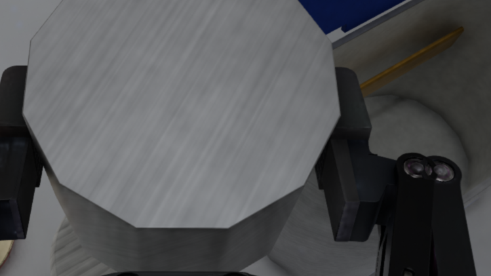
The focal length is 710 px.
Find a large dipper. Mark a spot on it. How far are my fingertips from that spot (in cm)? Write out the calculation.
Where the fingertips would meet: at (178, 106), depth ≈ 15.2 cm
Large dipper: at (206, 176), depth ≈ 12.3 cm
Ahead = object depth − fingertip depth = 12.3 − 15.2 = -2.9 cm
Right of the fingertips ≈ 0.4 cm
Down from the fingertips ≈ 1.1 cm
Straight-line distance = √(ahead² + right² + down²) = √((-2.9)² + 0.4² + 1.1²) = 3.1 cm
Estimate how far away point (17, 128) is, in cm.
13.6
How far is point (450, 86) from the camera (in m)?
0.422
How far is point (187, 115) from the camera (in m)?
0.128
